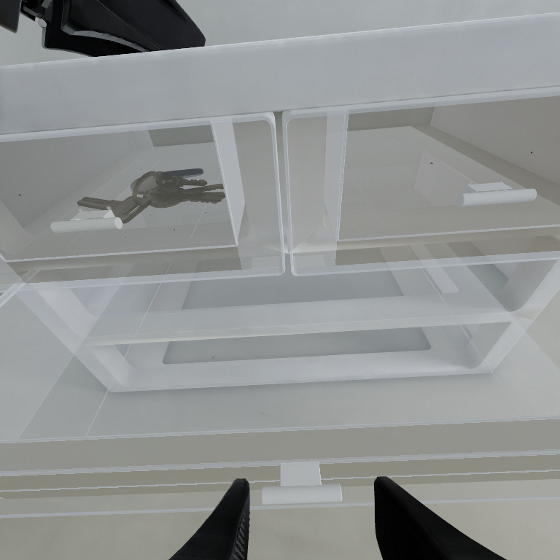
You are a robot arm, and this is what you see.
Q1. how far is it the surface at x=219, y=109 to the surface at x=526, y=41
Give it in metres. A rough figure will do.
A1. 0.10 meters

Q2. how far is it the surface at x=131, y=119 to the surface at x=170, y=67
Give it in metres. A rough figure will do.
A2. 0.02 meters

Q3. how far is it the surface at x=407, y=52 to the surface at x=284, y=109
Give it in metres. A rough figure will do.
A3. 0.04 meters

